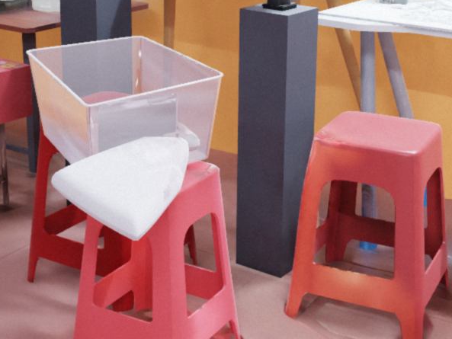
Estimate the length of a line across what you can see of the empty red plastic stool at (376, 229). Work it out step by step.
Actual size ≈ 44.6 cm
Edges: (366, 306), (392, 116)
Size in the image = √((392 − 366)² + (306 − 116)²) = 192 px
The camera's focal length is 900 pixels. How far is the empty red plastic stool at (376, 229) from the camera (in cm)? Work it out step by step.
Depth = focal length × actual size ÷ size in the image = 900 × 44.6 ÷ 192 = 209.1 cm
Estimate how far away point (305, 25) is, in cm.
217.9
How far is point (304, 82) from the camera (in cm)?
221.8
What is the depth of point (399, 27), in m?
2.27
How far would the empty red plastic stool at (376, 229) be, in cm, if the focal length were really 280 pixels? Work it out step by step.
Depth = focal length × actual size ÷ size in the image = 280 × 44.6 ÷ 192 = 65.0 cm
